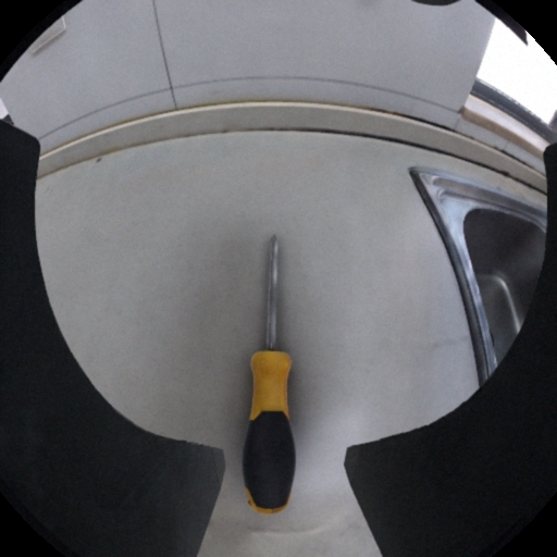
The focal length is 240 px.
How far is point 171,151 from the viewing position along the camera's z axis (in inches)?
11.42

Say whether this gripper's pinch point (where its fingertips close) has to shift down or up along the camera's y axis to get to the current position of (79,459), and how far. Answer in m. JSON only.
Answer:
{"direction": "up", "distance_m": 0.046}

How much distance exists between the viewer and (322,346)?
0.17m

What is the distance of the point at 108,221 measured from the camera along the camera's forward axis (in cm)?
23.0

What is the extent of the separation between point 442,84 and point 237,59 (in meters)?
0.30

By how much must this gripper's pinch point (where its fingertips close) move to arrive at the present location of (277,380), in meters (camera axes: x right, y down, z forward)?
(-0.003, -0.008, 0.056)

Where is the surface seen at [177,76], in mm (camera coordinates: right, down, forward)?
(-140, -280, 232)

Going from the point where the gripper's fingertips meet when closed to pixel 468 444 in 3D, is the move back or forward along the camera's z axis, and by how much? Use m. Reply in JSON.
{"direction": "back", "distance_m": 0.057}

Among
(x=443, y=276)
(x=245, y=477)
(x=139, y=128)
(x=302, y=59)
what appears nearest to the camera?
(x=245, y=477)

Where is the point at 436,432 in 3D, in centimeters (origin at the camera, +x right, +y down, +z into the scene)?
(3.2, 3.1, 3.4)

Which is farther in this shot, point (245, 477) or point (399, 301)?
point (399, 301)

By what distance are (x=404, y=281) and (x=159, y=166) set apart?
32.1cm

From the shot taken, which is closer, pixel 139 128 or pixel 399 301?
pixel 399 301

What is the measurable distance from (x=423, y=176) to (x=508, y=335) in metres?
0.42

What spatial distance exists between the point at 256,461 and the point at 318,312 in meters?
0.12

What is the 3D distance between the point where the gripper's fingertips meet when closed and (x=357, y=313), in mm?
123

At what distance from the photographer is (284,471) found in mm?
106

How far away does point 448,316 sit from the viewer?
0.586 ft

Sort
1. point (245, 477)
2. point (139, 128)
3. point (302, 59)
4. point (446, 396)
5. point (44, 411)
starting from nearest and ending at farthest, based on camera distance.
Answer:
1. point (44, 411)
2. point (245, 477)
3. point (446, 396)
4. point (302, 59)
5. point (139, 128)

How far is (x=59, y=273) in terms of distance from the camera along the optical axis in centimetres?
19.8

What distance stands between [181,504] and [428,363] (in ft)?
0.62

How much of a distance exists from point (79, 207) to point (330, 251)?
333 mm

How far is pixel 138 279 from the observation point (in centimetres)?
19.5

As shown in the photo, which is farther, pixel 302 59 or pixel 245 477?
pixel 302 59

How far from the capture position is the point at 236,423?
0.470 feet

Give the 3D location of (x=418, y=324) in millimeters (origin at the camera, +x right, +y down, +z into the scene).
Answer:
(117, 39, 176)

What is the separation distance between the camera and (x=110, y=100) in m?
0.24
